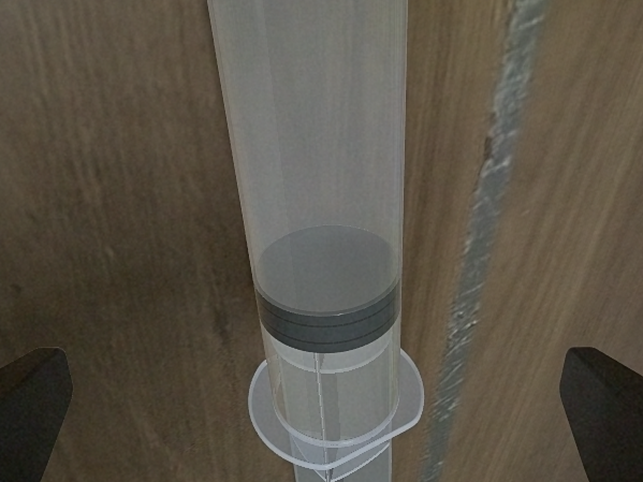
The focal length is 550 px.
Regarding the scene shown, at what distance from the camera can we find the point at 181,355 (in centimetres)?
20.0

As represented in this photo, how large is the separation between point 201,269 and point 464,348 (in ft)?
0.534

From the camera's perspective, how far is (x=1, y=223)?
0.481 ft

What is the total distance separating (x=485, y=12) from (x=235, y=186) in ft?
0.342

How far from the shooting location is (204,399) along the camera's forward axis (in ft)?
0.711

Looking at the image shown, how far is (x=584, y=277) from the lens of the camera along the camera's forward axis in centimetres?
31.3

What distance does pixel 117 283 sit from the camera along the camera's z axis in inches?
6.79

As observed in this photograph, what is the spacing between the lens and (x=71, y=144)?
0.474 ft

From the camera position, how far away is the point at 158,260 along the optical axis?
17.5 cm

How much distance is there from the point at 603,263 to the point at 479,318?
93 millimetres

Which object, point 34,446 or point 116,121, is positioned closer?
point 34,446

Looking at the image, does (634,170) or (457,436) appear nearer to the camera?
(634,170)

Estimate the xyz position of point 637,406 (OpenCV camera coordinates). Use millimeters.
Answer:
(43, 23, 75)

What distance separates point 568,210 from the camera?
271mm

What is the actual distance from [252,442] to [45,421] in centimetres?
16.7

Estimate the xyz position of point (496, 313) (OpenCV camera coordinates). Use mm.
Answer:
(92, 38, 287)

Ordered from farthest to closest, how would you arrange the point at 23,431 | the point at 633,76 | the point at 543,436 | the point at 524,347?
1. the point at 543,436
2. the point at 524,347
3. the point at 633,76
4. the point at 23,431
